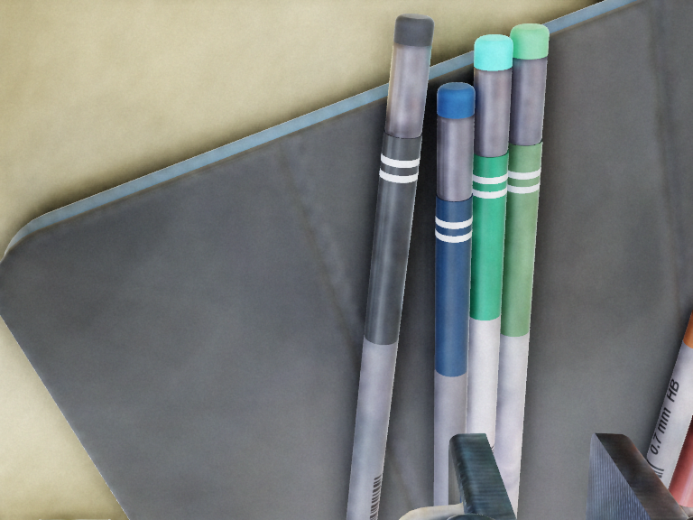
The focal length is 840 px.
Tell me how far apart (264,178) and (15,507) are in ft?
0.33

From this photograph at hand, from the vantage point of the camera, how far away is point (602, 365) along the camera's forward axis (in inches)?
8.02

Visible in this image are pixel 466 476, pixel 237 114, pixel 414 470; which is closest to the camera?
pixel 466 476

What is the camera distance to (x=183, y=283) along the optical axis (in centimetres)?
16.5

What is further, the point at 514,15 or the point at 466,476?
the point at 514,15

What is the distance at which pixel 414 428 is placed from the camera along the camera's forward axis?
0.648ft

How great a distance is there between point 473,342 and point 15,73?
0.11 meters

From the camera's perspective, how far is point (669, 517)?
12.9 centimetres

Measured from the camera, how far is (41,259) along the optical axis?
0.15 metres

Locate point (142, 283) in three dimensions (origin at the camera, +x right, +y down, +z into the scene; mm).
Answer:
(-40, 5, 163)

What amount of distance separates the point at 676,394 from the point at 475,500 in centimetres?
9.5

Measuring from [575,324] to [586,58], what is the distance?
0.06 m

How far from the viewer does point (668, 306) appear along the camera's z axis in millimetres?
200

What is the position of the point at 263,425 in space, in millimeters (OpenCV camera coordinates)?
(-18, 37, 186)

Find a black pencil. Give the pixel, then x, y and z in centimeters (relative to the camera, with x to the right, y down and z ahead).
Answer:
[359,504], at (0.3, 5.7, 19.5)

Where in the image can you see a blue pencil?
(446, 400)

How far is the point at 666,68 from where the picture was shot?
0.17 meters

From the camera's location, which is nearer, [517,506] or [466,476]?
[466,476]

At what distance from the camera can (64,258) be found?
0.16 metres
